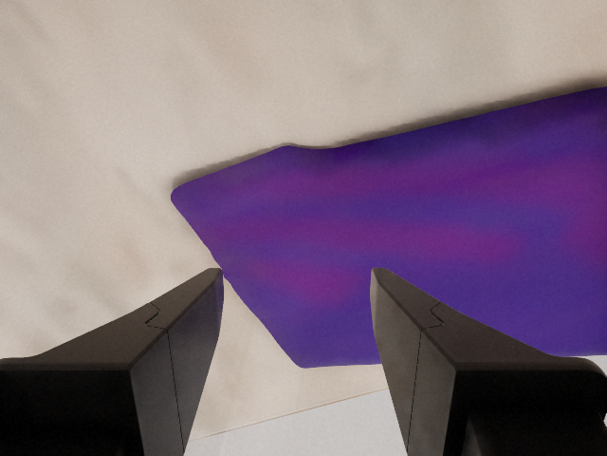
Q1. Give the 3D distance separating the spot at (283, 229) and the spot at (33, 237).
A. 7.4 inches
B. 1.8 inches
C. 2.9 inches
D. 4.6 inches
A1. A

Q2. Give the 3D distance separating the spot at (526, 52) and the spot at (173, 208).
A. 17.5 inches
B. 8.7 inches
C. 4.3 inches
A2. B

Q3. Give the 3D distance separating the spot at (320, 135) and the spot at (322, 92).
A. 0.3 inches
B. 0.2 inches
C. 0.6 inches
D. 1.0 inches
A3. D

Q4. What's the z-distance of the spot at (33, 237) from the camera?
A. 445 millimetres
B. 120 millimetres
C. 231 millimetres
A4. A

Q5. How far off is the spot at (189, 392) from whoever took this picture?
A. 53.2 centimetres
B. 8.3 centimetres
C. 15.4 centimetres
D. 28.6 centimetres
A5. C

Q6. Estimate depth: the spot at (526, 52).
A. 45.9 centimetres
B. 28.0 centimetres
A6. B

